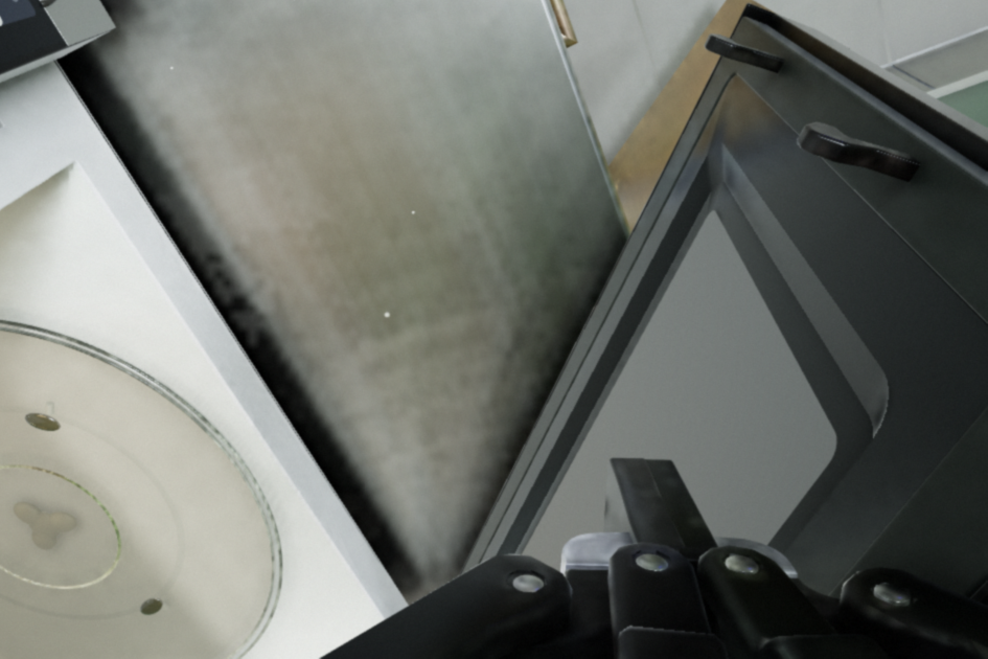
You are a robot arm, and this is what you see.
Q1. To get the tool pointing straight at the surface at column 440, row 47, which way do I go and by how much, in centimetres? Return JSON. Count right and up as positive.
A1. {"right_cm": -5.0, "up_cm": 10.2}

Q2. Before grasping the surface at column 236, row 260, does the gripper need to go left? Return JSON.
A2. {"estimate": true}

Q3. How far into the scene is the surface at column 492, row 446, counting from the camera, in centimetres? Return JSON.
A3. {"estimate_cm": 45.7}

